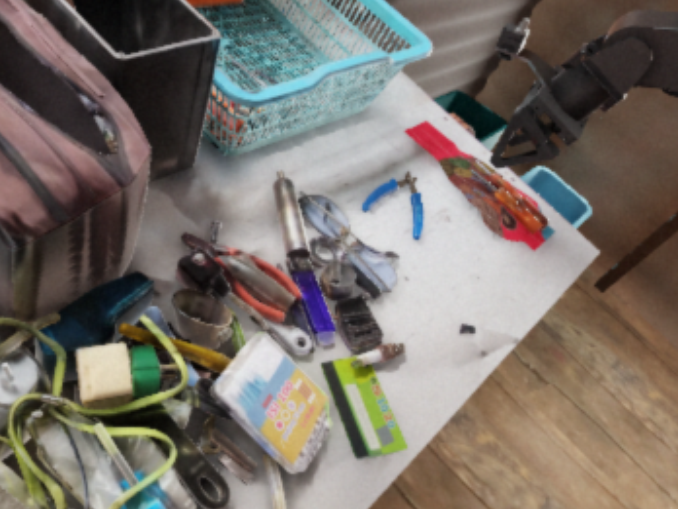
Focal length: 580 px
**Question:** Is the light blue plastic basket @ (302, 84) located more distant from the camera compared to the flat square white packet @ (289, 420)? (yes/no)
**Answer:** Yes.

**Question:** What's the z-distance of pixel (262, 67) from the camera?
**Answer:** 75.4 cm.

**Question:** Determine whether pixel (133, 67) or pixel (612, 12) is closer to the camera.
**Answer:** Pixel (133, 67).

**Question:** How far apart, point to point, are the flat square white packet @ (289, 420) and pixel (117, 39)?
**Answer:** 42.0 cm.

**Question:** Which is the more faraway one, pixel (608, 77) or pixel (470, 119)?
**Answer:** Pixel (470, 119).

